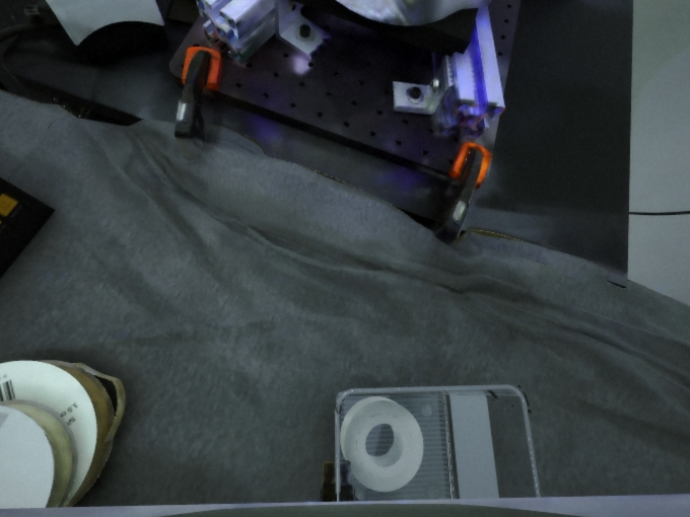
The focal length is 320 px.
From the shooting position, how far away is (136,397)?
0.218m

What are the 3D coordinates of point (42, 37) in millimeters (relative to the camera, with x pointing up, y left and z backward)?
(199, 273, -280)

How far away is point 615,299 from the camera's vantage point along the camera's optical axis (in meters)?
0.303

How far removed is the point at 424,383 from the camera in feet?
0.810

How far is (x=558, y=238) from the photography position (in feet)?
1.009

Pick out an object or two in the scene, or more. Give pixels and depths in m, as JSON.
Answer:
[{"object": "white tape roll", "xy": [408, 429], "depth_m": 0.202}]

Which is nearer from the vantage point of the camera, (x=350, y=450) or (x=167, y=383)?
(x=350, y=450)

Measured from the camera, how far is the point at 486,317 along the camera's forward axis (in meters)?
0.262

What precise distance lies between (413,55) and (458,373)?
30.8cm

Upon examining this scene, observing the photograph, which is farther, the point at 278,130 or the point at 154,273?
the point at 278,130

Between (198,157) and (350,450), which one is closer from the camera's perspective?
(350,450)

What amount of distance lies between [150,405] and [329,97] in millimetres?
293

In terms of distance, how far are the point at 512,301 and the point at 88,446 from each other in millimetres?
320

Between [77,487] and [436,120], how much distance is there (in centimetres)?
38.3

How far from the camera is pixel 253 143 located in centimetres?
27.1

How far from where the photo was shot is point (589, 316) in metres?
0.268

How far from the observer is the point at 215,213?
10.16 inches

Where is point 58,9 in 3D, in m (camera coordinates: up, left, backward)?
(0.188, 0.217, -0.236)
